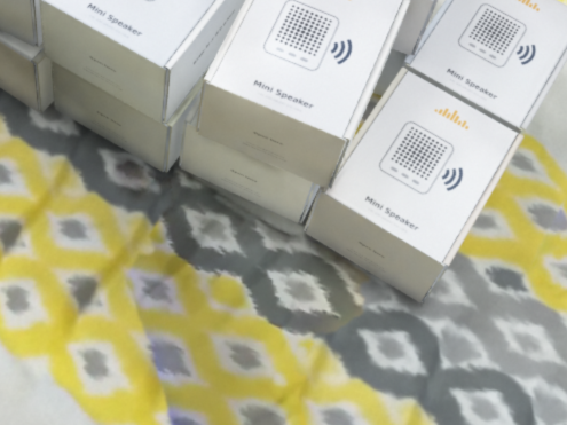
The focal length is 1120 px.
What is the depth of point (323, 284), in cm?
103.2
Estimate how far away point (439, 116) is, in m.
1.031
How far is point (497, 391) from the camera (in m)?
1.002
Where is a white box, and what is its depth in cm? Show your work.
Pixel: (302, 49)
Edges: (226, 34), (371, 95)
Span in the image = √((371 - 226)² + (95 - 34)²) = 157 px
Actual span ≈ 13.1 cm
Distance from the camera = focal length × actual span / span in the image = 1120 × 13.1 / 157 = 93.5 cm
